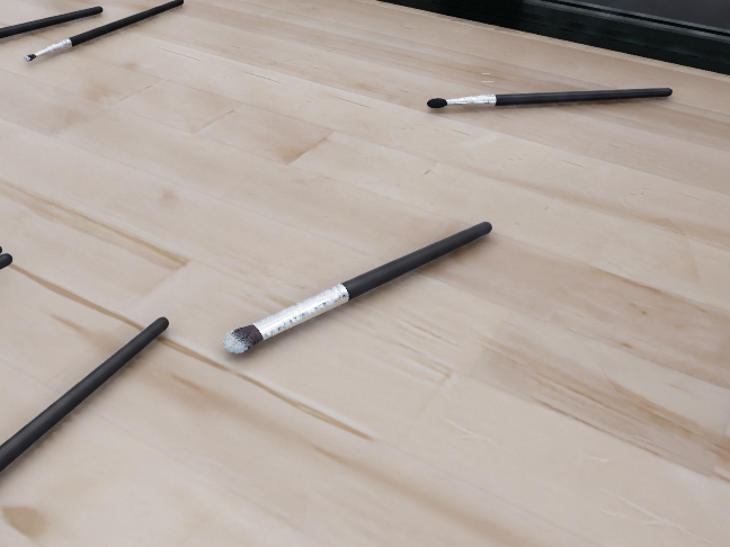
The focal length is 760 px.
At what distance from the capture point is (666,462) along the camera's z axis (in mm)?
247

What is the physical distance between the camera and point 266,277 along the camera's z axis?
0.317m

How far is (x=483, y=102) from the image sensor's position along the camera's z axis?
44.1cm

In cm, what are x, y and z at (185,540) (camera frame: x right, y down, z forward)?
(-5.3, 7.9, 21.6)

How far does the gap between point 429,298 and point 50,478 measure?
0.519 feet

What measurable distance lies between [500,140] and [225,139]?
0.483 feet

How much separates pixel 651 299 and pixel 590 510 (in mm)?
112

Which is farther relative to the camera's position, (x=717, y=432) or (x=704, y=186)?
(x=704, y=186)

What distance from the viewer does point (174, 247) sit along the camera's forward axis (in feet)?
1.089

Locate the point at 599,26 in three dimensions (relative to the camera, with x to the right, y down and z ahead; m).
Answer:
(0.150, -0.158, 0.509)

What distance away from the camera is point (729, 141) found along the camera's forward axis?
0.420 metres

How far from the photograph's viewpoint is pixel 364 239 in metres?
0.341

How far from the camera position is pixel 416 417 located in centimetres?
25.8

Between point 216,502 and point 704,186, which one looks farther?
point 704,186

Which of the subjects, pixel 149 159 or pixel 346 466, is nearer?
pixel 346 466

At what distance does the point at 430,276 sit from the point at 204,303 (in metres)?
0.095

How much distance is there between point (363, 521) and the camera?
8.83 inches

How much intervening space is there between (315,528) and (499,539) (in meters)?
0.055

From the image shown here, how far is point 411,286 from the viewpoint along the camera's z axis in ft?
1.033

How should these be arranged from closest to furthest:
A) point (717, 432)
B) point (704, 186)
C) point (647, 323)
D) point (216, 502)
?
point (216, 502)
point (717, 432)
point (647, 323)
point (704, 186)

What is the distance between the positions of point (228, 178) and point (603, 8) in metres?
0.290

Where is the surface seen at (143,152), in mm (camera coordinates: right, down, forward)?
(-116, -63, 397)

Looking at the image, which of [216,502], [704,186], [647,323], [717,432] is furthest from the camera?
[704,186]
